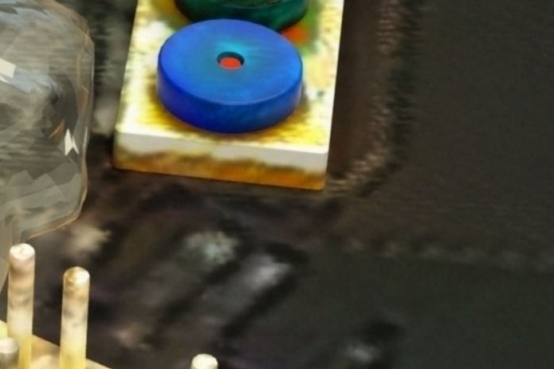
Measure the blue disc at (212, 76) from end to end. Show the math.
True size ≈ 3.6 cm
Opposite edges: (156, 76), (301, 76)
Apparent size = 301 - 156 = 145 px
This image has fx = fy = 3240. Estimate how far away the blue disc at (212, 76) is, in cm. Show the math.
Depth = focal length × true size / apparent size = 3240 × 3.6 / 145 = 80.4 cm
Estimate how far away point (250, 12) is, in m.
0.82
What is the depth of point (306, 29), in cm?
83.4
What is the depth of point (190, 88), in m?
0.80
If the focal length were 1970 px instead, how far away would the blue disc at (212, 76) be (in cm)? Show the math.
Depth = focal length × true size / apparent size = 1970 × 3.6 / 145 = 48.9 cm
